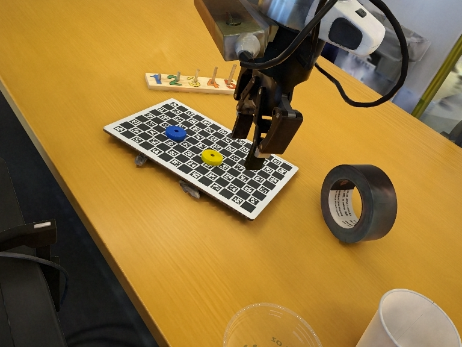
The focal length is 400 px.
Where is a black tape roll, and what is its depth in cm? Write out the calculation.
Location: (370, 191)
Edge pixels: (359, 164), (359, 242)
Size in pixels = 242 - 164 = 78 px
Physical size ~ 11.6 cm
Depth = focal length * physical size / size in pixels = 400 * 11.6 / 78 = 59.5 cm
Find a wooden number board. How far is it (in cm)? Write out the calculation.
Location: (222, 86)
Edge pixels: (145, 79), (232, 79)
Size in pixels = 232 - 145 = 87 px
Physical size ~ 19.7 cm
Depth = focal length * physical size / size in pixels = 400 * 19.7 / 87 = 90.6 cm
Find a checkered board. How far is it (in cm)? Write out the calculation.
Location: (157, 146)
Edge pixels: (127, 116), (273, 197)
Size in pixels = sqrt((273 - 127)**2 + (197 - 116)**2) = 167 px
Physical size ~ 30.0 cm
Depth = focal length * physical size / size in pixels = 400 * 30.0 / 167 = 71.9 cm
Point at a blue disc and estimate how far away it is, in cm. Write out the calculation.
Location: (179, 133)
Edge pixels: (165, 133), (186, 133)
Size in pixels = 186 - 165 = 21 px
Physical size ~ 3.7 cm
Depth = focal length * physical size / size in pixels = 400 * 3.7 / 21 = 70.5 cm
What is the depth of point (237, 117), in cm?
53.0
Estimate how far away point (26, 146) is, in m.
2.068
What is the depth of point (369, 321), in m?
0.543
